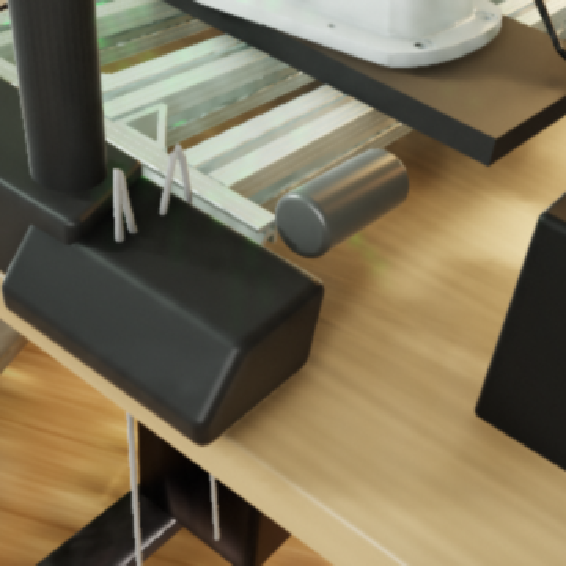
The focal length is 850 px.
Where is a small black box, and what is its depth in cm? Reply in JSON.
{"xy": [183, 360], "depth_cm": 33.5}
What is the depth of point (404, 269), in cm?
45.6
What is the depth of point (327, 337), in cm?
40.6
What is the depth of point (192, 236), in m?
0.368
